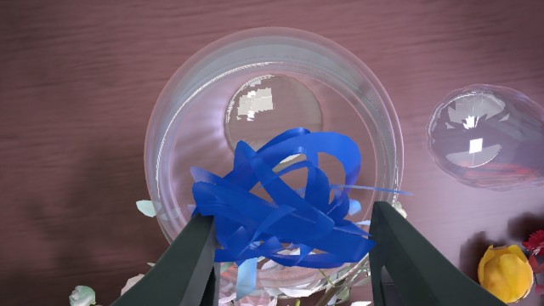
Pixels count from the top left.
dist the red flower at x=536, y=241 to the small clear container at x=473, y=142 (cm) = 12
the red flower at x=536, y=241 camera range (cm) = 36
the surface at x=2, y=79 ↔ the yellow tulip at x=498, y=273 distance (cm) = 37
the yellow tulip at x=498, y=273 depth (from camera) (cm) = 35
